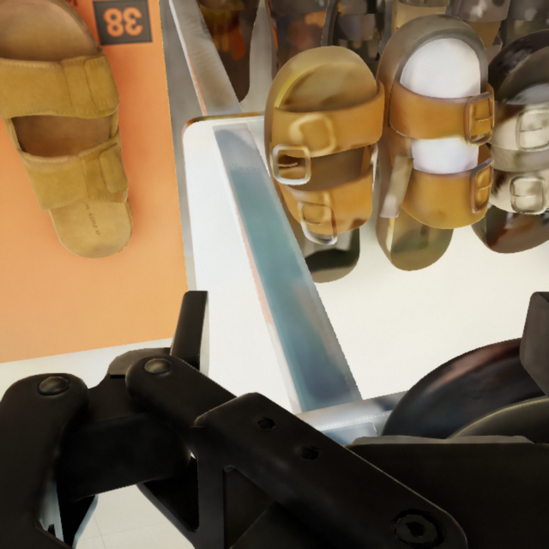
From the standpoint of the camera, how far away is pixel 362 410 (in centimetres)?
29.7

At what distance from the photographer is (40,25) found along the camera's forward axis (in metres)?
0.449

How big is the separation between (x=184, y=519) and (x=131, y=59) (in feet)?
1.514

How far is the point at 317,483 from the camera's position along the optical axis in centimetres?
7.8

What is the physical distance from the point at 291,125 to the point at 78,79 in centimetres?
16.9

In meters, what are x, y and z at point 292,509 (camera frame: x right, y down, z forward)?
(0.002, 0.031, 0.080)

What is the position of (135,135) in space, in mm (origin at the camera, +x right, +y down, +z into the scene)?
(-126, -126, 541)

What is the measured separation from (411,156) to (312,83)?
0.357 feet

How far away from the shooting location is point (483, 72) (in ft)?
1.712

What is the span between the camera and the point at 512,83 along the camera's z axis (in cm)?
54.3

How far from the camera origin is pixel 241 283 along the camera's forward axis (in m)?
0.669

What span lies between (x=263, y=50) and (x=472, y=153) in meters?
0.535

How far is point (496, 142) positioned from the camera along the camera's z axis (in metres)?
0.557

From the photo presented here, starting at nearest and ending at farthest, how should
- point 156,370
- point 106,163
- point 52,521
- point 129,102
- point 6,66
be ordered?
point 52,521 → point 156,370 → point 6,66 → point 106,163 → point 129,102

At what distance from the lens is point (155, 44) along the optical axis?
0.493 m

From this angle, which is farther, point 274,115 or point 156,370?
point 274,115

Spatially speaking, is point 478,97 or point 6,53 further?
point 478,97
